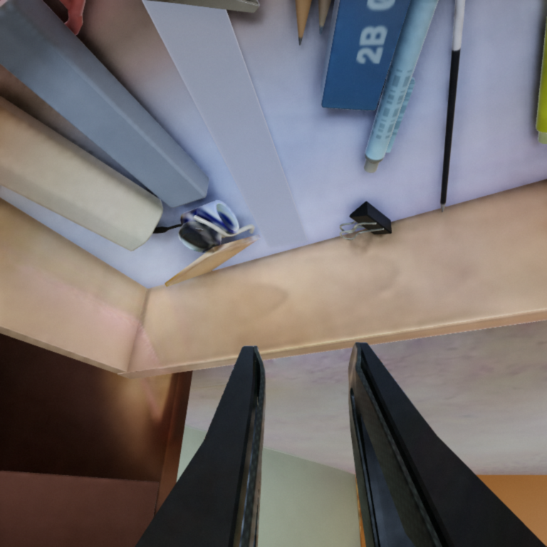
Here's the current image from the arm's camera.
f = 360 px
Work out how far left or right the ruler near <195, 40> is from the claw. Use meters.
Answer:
left 0.040m
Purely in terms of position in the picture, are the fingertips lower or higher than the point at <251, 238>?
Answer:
lower
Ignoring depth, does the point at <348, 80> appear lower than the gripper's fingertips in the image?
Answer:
no
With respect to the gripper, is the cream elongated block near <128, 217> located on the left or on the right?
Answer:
left
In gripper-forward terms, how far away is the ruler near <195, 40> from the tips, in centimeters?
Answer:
10.6cm
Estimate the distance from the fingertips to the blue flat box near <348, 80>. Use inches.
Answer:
4.3in
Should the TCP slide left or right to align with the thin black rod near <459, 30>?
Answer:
right
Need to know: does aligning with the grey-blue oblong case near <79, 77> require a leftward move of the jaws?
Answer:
yes
